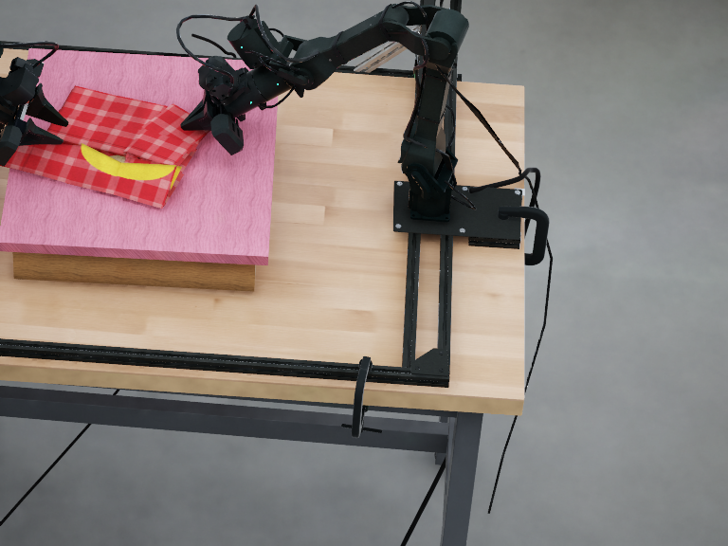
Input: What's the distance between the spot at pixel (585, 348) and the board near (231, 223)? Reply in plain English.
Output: Straight-line distance, the spot at pixel (585, 348) to the board near (231, 223): 1.42 meters.
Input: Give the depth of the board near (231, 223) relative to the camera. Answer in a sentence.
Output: The range from the camera to the board near (231, 223) is 4.41 meters.
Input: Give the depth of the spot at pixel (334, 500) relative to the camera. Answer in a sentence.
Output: The distance between the lens and the spot at pixel (334, 500) is 5.31 meters.
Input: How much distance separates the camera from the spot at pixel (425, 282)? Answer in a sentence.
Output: The picture puts the spot at pixel (425, 282) at a depth of 4.48 meters.
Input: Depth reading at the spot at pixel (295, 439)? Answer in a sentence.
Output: Measured from the camera, the spot at pixel (295, 439) is 4.92 meters away.
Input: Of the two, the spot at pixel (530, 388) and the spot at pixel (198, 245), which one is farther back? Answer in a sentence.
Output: Between the spot at pixel (530, 388) and the spot at pixel (198, 245), the greater distance from the camera belongs to the spot at pixel (530, 388).
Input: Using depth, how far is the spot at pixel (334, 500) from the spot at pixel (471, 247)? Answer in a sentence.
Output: A straight line from the spot at pixel (334, 500) to the spot at pixel (471, 247) would be 0.93 meters long.
